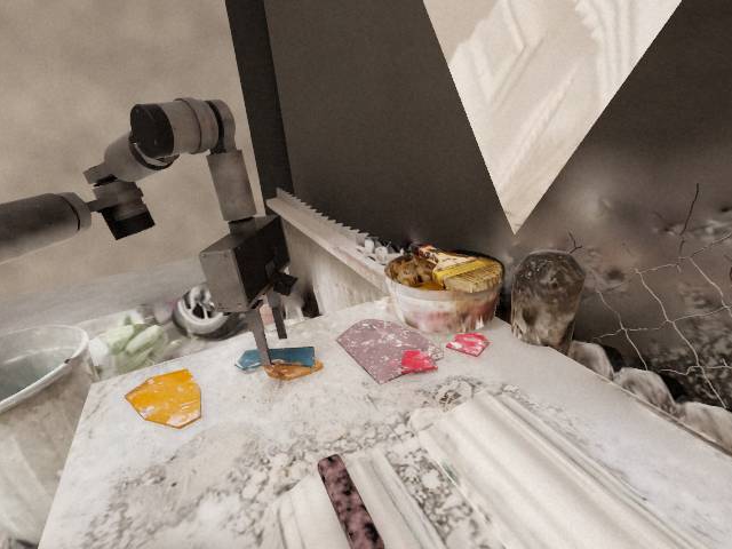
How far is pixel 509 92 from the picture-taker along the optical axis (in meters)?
0.486

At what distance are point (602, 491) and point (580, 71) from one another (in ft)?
1.286

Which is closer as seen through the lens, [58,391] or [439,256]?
[439,256]

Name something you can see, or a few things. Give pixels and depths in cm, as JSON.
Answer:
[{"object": "dark mottled cylinder", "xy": [554, 289], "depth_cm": 52.1}]

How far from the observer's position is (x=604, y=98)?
414 millimetres

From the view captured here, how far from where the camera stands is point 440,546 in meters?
0.310

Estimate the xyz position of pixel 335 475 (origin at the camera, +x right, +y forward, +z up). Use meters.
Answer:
(-0.028, 0.346, -0.180)

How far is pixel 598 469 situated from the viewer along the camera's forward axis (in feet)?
1.192

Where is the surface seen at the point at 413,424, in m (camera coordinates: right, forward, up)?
(0.052, 0.435, -0.168)

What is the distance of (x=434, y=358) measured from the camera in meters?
0.551

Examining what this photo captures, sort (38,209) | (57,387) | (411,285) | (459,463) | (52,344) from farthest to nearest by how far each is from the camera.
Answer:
(52,344) → (57,387) → (411,285) → (38,209) → (459,463)

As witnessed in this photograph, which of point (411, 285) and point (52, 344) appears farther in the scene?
point (52, 344)

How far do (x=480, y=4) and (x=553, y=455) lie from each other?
50.7 cm

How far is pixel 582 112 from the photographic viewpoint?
432 mm

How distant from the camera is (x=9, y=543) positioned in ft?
3.517

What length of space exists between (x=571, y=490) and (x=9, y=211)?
2.150 ft

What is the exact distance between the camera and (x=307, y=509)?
0.344 m

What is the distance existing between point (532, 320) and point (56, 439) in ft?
4.231
